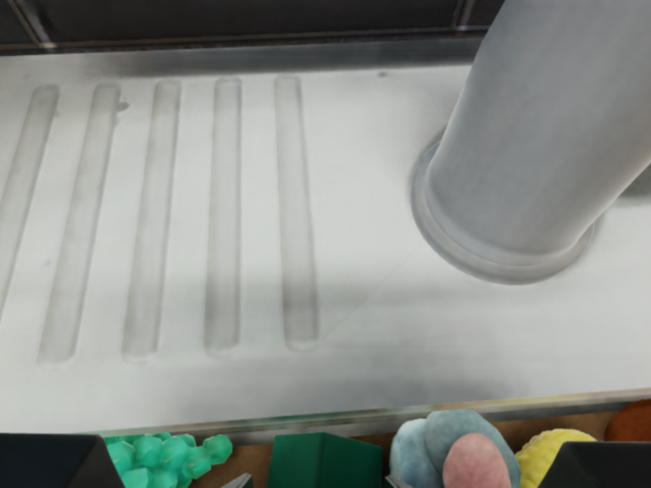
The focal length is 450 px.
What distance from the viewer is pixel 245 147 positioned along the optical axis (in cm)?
12.8

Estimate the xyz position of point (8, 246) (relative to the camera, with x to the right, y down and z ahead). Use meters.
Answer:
(-0.080, 0.001, 0.113)

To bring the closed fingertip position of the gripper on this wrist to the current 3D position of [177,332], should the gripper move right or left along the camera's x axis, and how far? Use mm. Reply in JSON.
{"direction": "left", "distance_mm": 31}

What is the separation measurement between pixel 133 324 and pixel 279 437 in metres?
0.087

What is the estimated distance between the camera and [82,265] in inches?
4.36

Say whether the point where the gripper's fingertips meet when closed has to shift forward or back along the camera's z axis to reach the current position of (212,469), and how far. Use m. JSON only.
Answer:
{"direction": "forward", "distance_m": 0.029}

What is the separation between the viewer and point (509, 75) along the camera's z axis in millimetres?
75

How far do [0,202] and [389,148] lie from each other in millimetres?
106

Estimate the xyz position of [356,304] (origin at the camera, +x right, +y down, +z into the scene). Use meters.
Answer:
(0.007, 0.014, 0.107)

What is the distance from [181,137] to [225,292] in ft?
0.164

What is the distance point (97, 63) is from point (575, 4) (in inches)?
5.33

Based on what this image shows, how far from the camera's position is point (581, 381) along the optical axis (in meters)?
0.100

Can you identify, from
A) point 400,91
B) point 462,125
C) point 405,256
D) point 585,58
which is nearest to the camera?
point 585,58

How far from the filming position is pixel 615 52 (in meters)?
0.062

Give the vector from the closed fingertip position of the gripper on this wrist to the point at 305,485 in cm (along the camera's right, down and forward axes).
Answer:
(-0.4, -0.2, -0.3)

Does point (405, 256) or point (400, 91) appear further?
point (400, 91)

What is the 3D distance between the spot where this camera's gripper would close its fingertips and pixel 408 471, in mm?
31

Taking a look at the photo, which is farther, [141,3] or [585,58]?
[141,3]

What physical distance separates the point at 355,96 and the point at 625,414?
0.541 ft

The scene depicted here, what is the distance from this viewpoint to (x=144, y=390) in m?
0.096

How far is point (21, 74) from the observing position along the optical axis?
139 mm

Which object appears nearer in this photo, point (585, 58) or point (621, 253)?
point (585, 58)

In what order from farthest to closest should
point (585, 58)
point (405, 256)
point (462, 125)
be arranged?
point (405, 256) → point (462, 125) → point (585, 58)

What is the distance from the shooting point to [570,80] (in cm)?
6.7

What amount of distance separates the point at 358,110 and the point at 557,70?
73 mm

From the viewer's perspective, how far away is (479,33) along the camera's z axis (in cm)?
15.1

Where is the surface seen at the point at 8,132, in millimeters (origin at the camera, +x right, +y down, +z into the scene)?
(-91, -32, 128)
